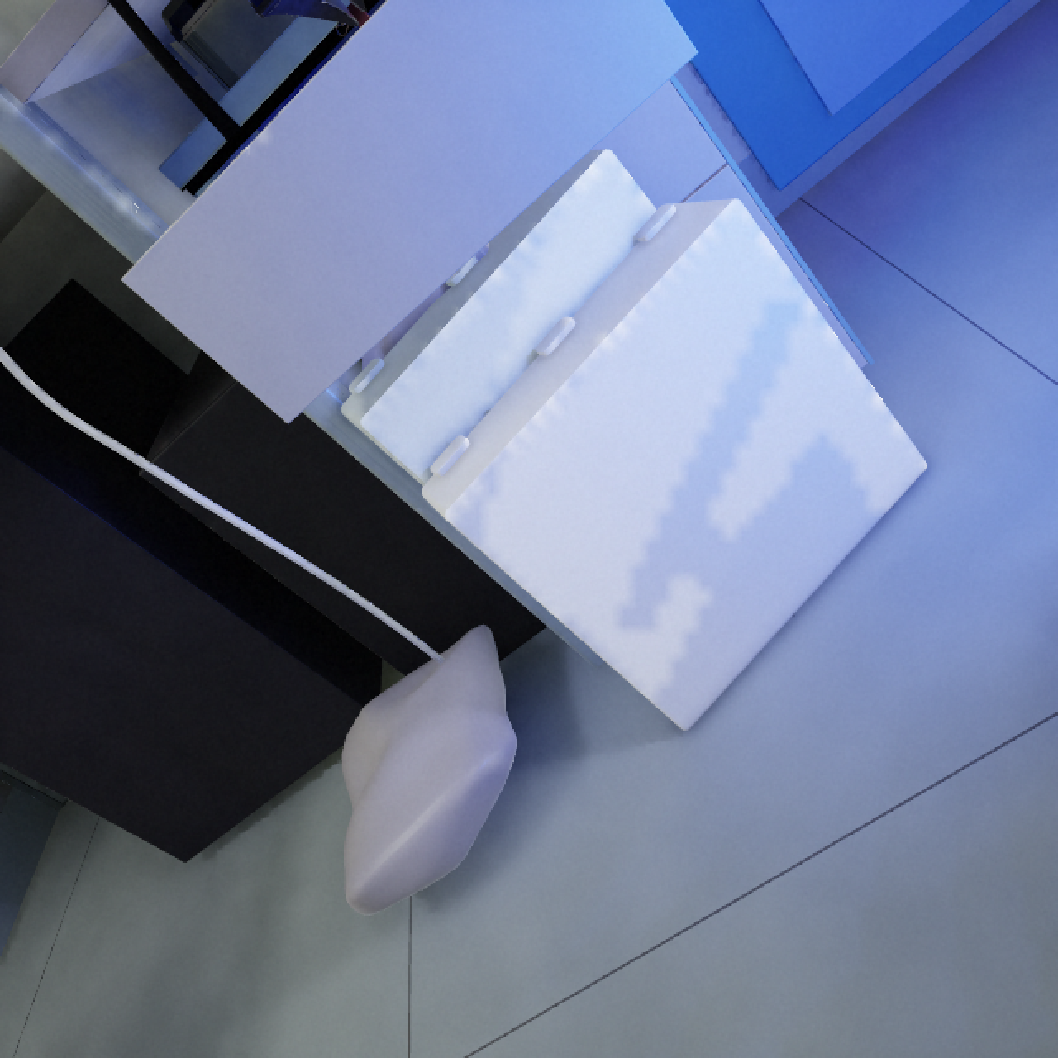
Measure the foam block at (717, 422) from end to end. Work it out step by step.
Actual size ≈ 33.7 cm
Edges: (549, 611), (818, 309)
Size in pixels = √((818 - 549)² + (611 - 309)²) = 404 px
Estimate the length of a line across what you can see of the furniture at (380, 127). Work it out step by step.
Actual size ≈ 14.8 cm
Edges: (324, 65), (486, 244)
Size in pixels = √((486 - 324)² + (244 - 65)²) = 241 px
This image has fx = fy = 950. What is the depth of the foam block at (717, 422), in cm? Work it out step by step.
Depth = focal length × actual size / size in pixels = 950 × 33.7 / 404 = 79.2 cm
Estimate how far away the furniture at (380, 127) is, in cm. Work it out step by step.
Depth = focal length × actual size / size in pixels = 950 × 14.8 / 241 = 58.3 cm
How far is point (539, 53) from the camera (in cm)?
59.4
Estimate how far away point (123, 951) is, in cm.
135.9
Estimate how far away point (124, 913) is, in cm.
143.2
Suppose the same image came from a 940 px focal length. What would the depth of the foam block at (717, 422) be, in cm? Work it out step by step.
Depth = focal length × actual size / size in pixels = 940 × 33.7 / 404 = 78.4 cm
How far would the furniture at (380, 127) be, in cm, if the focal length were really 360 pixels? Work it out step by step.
Depth = focal length × actual size / size in pixels = 360 × 14.8 / 241 = 22.1 cm
